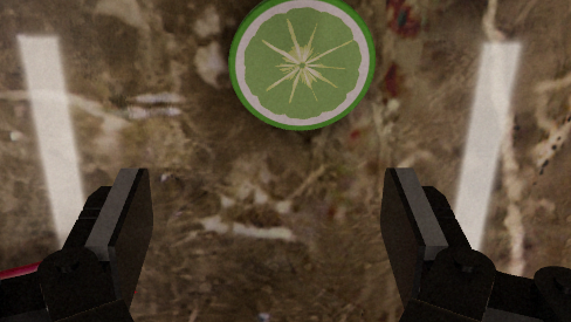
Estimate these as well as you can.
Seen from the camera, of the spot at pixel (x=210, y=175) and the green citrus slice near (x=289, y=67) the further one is the spot at pixel (x=210, y=175).
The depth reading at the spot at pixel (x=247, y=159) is 22.3 cm.
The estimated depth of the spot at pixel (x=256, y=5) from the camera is 19.2 cm.
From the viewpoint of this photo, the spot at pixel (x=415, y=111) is 21.7 cm away.
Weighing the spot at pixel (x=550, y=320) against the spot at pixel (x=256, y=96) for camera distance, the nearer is the spot at pixel (x=550, y=320).
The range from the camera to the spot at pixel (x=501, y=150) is 22.7 cm.
